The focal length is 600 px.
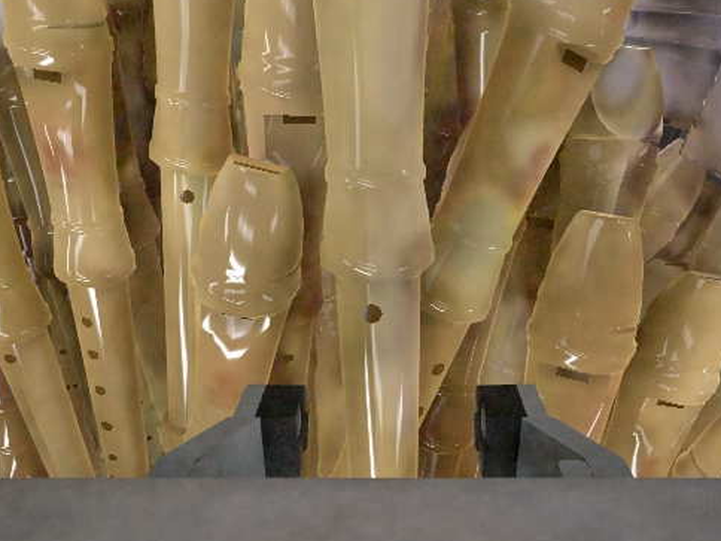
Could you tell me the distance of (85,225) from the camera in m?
0.230

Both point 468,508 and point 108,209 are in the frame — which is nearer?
point 468,508

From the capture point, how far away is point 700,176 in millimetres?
260

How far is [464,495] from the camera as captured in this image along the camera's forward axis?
9.8 cm

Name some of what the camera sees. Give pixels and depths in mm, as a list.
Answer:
- cream recorder (386, 242): 145 mm

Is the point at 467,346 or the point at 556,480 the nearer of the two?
the point at 556,480

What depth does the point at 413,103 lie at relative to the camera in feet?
0.461

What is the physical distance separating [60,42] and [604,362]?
19.4 cm

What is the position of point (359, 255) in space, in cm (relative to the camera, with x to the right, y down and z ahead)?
(0.0, -0.4, 14.6)

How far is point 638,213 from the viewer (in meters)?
0.195

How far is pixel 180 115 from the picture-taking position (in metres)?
0.210

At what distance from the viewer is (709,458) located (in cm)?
18.6

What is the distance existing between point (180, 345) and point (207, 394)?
0.057 m

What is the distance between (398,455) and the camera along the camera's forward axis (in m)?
0.168

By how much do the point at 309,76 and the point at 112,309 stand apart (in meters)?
0.142

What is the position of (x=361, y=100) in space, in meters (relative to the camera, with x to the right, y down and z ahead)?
(0.000, -0.038, 0.137)

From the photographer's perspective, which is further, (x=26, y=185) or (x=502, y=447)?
(x=26, y=185)

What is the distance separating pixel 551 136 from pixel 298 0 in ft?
0.248
